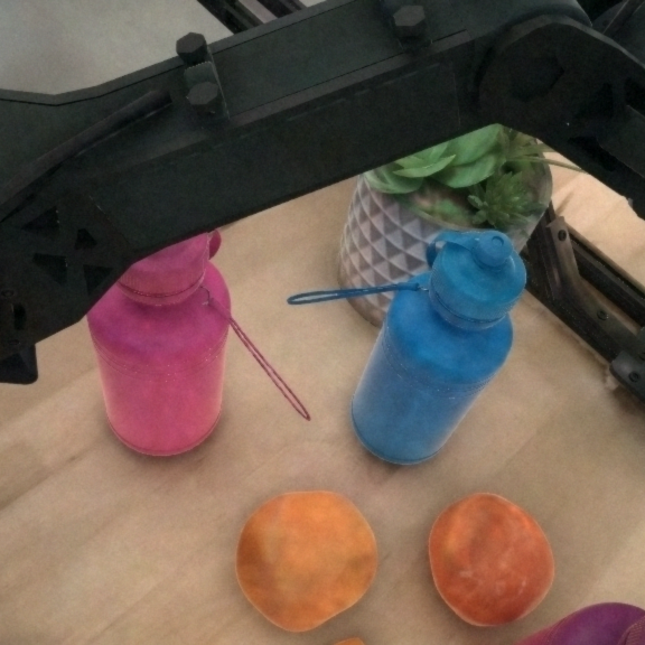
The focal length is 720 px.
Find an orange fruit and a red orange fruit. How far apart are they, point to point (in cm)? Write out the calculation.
Orange fruit: at (332, 559), depth ≈ 37.3 cm
Red orange fruit: at (468, 543), depth ≈ 40.4 cm
Offset across the image ≈ 7.5 cm
Depth offset = 40.4 - 37.3 = 3.1 cm
Distance = √(offset across the image² + depth offset²) = √(7.5² + 3.1²) = 8.1 cm
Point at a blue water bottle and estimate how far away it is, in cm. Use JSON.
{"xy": [388, 405], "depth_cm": 43.2}
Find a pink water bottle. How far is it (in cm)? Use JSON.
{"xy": [156, 347], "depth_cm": 35.0}
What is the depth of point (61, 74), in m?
1.80
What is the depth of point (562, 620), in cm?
33.6
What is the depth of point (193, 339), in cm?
35.7
